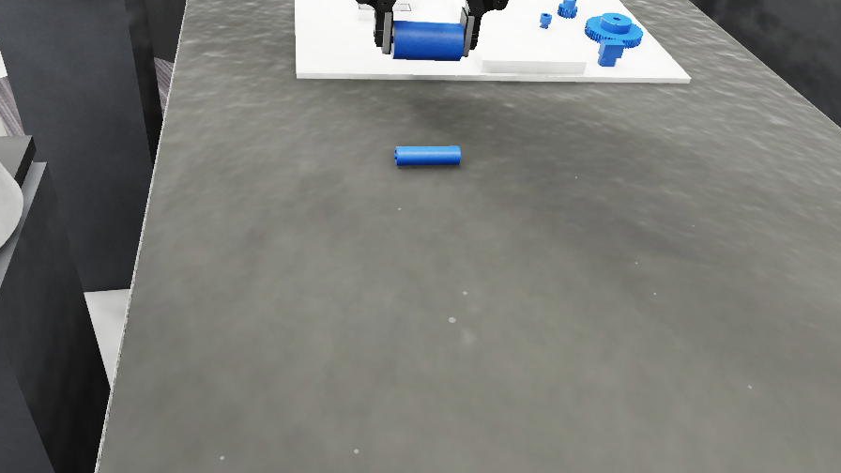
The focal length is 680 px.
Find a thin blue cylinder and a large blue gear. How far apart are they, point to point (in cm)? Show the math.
Thin blue cylinder: at (432, 159), depth: about 51.5 cm
Large blue gear: at (598, 32), depth: about 72.1 cm
Difference in the image plane: about 22.1 cm
Depth difference = 72.1 - 51.5 = 20.6 cm
Total distance = sqrt(difference in the image plane^2 + depth difference^2) = sqrt(22.1^2 + 20.6^2) = 30.2 cm
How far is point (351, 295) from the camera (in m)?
0.409
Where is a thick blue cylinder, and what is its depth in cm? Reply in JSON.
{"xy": [430, 34], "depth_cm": 56.2}
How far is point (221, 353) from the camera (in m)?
0.365
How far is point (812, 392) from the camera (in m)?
0.389
